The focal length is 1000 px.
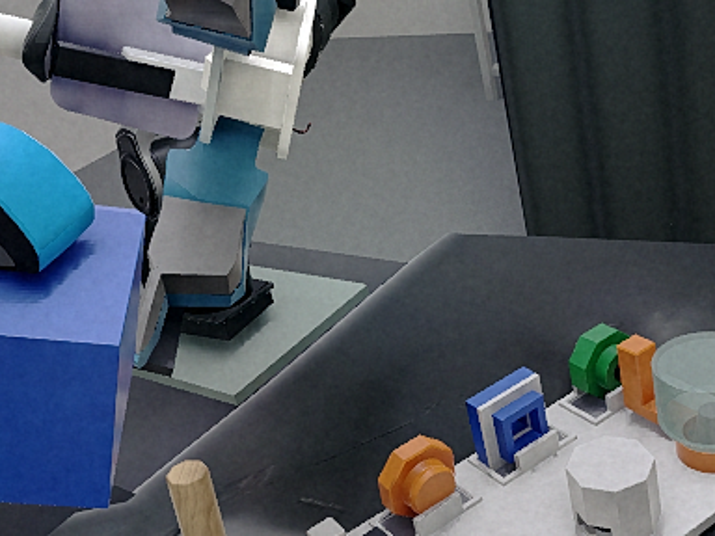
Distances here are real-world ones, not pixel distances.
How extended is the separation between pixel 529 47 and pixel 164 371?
4.560 feet

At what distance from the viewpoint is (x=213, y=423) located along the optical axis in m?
0.785

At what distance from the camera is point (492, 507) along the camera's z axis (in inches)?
21.84

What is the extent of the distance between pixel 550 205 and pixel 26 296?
5.352 ft

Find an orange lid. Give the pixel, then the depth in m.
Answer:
(421,460), 0.544 m

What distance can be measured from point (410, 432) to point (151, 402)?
0.913 feet

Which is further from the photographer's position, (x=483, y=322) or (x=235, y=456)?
(x=483, y=322)

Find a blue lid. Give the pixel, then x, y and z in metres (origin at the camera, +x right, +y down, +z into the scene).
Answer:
(499,419), at (0.080, 0.085, 0.561)

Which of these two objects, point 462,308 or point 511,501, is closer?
point 511,501

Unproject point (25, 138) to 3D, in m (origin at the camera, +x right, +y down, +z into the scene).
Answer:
(-0.078, -0.030, 0.233)

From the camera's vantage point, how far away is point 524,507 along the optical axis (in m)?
0.549

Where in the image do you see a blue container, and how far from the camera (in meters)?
(4, 388), 0.207 meters

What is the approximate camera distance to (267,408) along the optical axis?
0.710m

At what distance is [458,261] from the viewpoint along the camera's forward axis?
0.843 metres

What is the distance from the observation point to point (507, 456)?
572 millimetres

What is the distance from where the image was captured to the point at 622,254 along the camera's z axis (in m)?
0.790

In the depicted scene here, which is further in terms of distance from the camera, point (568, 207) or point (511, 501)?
point (568, 207)

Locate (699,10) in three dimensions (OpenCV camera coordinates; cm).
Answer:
(47.2, -35.6, 138.9)

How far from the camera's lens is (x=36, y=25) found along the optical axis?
0.476m
